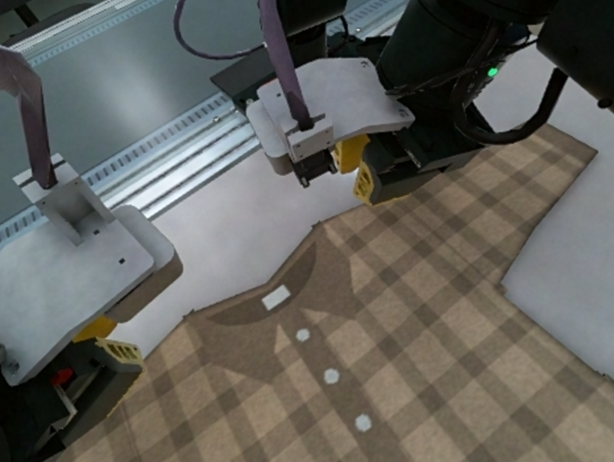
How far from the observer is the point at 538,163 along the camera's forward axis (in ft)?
1.065

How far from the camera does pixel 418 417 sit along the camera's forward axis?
23.4 centimetres

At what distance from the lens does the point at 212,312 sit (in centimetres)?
27.7

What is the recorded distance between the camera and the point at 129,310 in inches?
5.56

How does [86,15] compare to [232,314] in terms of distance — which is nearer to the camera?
[232,314]

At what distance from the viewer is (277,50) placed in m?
0.114

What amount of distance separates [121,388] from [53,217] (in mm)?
110

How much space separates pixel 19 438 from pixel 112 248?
0.263 ft

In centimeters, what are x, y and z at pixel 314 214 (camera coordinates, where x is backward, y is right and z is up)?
(-32.2, 0.5, 1.8)

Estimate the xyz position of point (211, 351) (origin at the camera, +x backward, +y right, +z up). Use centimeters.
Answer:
(-26.2, -8.1, -9.8)

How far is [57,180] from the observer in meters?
0.116

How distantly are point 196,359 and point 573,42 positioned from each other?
0.287 metres

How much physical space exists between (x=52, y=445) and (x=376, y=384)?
0.196m

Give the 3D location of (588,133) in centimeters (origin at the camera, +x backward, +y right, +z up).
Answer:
(-34.3, 27.9, 10.0)

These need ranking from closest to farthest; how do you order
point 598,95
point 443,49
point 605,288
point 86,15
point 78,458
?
point 598,95 < point 443,49 < point 78,458 < point 605,288 < point 86,15

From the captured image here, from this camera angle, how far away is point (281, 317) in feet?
0.891

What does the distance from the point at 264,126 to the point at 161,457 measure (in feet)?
0.798

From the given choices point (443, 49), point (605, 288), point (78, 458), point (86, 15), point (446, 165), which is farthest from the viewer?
point (86, 15)

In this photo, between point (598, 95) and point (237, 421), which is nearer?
point (598, 95)

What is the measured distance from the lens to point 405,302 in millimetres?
271

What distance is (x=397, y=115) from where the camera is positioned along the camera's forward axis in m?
0.166

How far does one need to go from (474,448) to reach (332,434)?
0.291 ft

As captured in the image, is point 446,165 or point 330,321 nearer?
point 446,165
